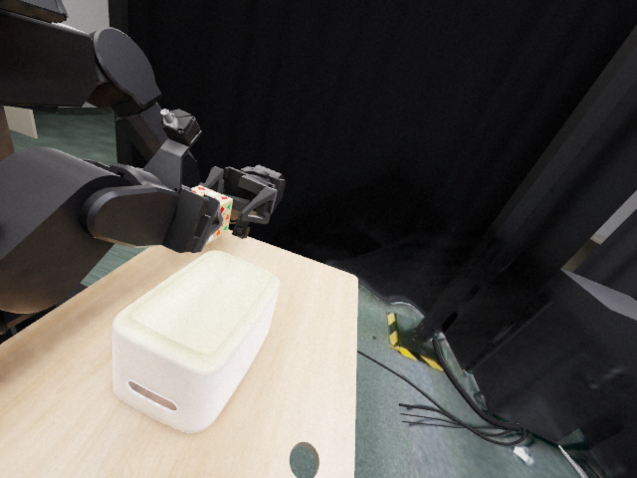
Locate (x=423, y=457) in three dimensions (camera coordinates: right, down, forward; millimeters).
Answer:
(448, 932, 1103)

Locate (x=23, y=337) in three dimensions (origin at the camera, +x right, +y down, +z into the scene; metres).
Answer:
(-0.488, 0.162, 0.428)

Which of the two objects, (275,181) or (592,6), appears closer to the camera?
(275,181)

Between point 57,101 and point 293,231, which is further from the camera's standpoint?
point 293,231

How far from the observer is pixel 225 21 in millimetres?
1424

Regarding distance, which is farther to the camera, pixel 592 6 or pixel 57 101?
pixel 592 6

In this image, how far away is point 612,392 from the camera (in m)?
1.097

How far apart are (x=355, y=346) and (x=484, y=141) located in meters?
1.321

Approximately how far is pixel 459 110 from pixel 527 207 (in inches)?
23.90

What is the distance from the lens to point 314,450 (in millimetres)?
427

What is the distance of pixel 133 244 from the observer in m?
0.220

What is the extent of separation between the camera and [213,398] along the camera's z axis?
0.371 meters

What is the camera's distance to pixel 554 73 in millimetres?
1247

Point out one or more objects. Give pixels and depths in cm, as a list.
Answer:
- white plastic bin (229, 313): 41.2 cm

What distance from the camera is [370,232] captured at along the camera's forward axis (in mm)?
1815

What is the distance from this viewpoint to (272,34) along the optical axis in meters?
1.436

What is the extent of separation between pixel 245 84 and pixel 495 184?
1585mm

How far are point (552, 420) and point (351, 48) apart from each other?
212.8 cm
